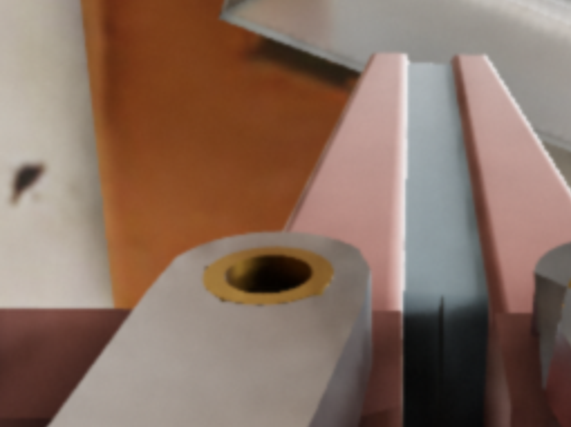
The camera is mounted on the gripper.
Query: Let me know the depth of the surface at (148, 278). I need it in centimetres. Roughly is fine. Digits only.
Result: 17
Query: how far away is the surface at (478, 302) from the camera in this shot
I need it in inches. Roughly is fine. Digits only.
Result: 2
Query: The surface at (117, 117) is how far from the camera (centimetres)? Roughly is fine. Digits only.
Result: 17
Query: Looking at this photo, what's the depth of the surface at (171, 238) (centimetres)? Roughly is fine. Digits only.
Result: 17
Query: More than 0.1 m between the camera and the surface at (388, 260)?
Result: no
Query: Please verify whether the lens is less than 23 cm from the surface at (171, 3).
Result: yes
